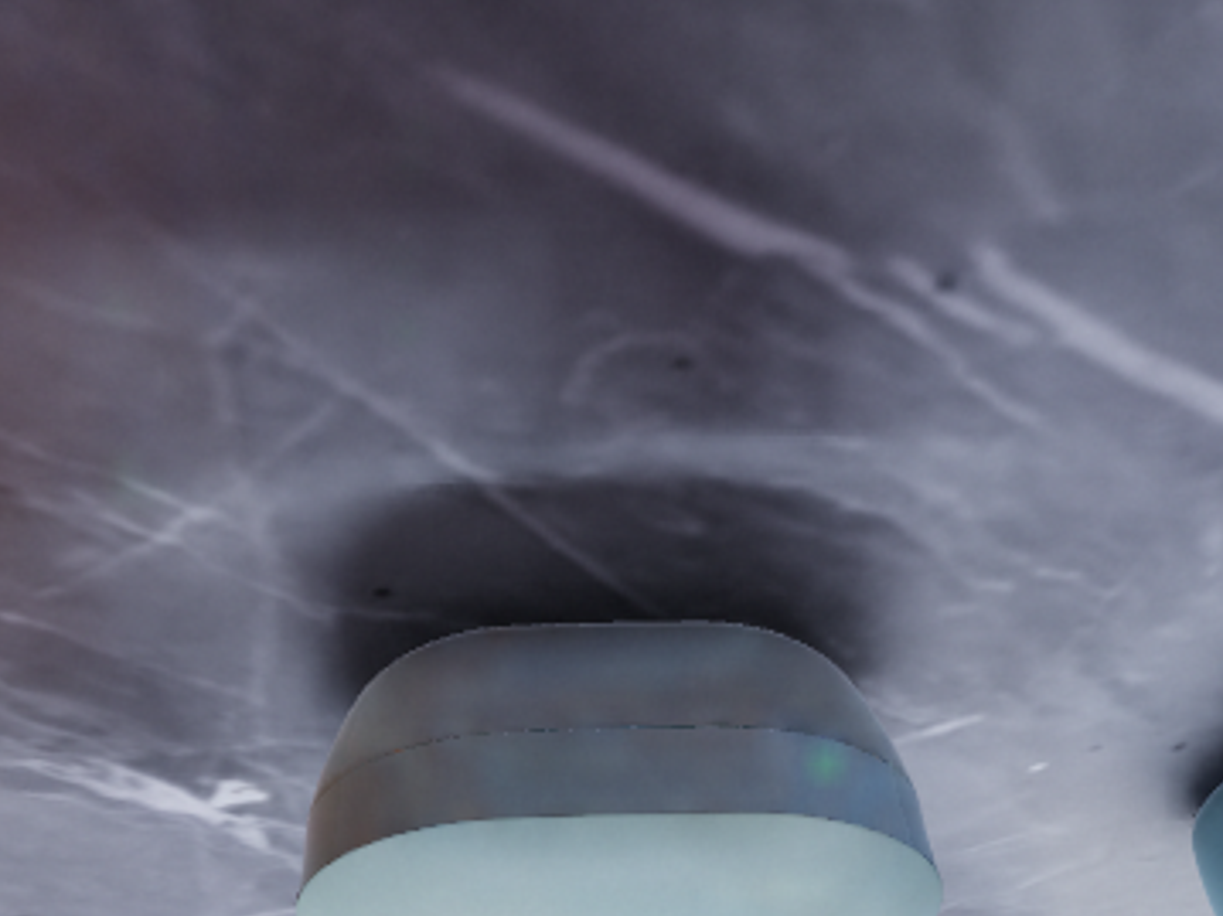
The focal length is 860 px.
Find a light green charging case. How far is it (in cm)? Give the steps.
Pixel: (560, 744)
Opposite edges: (306, 820), (923, 820)
Apparent size = 923 - 306 = 617 px
Physical size ~ 5.3 cm
Distance from the camera = focal length * physical size / apparent size = 860 * 5.3 / 617 = 7.4 cm
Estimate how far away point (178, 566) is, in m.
0.084
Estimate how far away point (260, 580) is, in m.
0.085
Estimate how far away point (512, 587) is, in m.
0.086
